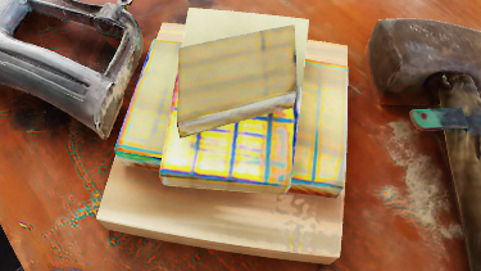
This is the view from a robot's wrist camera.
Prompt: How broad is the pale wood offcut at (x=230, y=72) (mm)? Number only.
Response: 55

